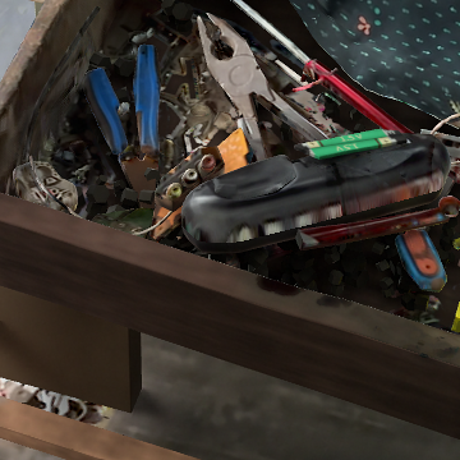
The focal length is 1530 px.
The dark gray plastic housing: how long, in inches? 6.5
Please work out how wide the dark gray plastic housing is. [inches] 2.0
